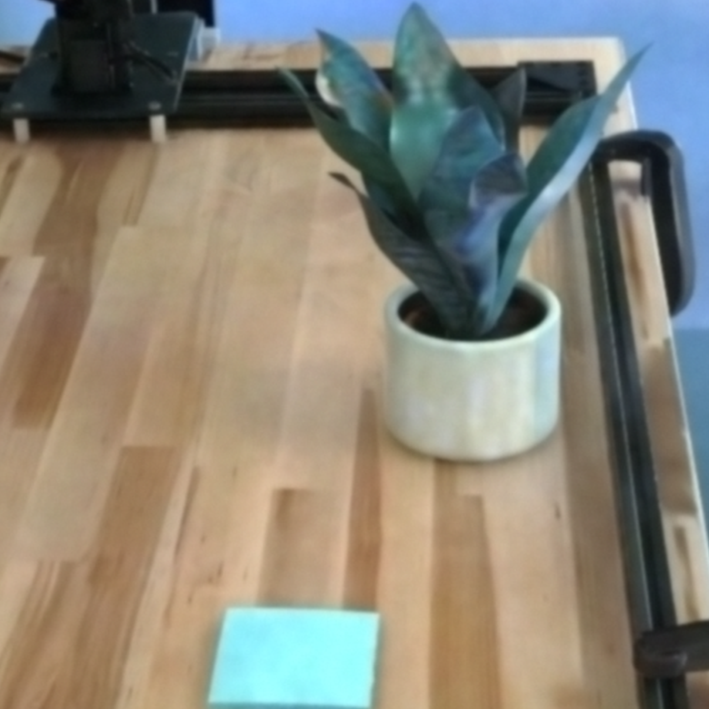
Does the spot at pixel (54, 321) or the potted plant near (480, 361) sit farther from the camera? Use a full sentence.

Seen from the camera, of the spot at pixel (54, 321) and the potted plant near (480, 361) the further one is the spot at pixel (54, 321).

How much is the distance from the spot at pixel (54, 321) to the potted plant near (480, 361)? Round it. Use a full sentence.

The straight-line distance between the spot at pixel (54, 321) and the potted plant near (480, 361) is 33 cm.

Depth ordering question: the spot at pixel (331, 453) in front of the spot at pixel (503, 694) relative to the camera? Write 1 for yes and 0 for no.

0

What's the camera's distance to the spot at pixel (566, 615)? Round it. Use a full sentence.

The camera is separated from the spot at pixel (566, 615) by 103 cm.

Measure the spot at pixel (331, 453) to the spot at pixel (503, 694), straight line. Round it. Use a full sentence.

The estimated distance from the spot at pixel (503, 694) to the spot at pixel (331, 453) is 24 cm.

